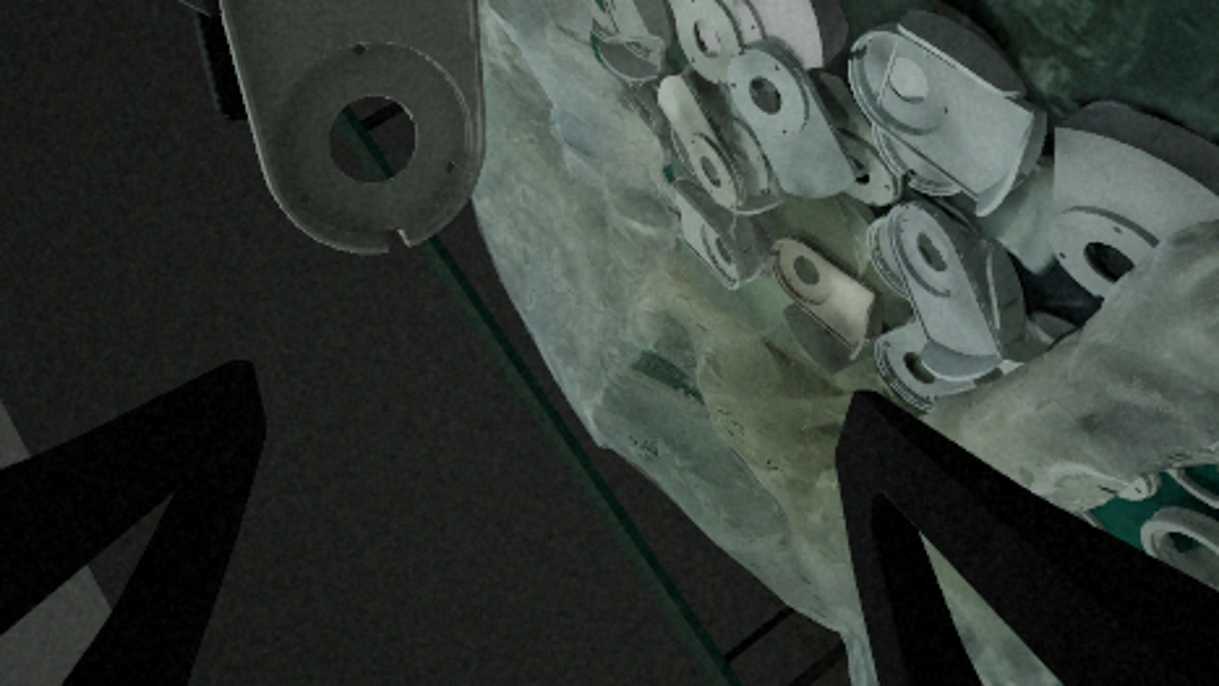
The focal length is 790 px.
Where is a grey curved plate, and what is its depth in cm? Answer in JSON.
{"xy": [935, 37], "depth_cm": 30.6}
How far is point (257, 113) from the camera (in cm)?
16.9
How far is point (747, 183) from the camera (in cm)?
47.5
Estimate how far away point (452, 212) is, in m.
0.20
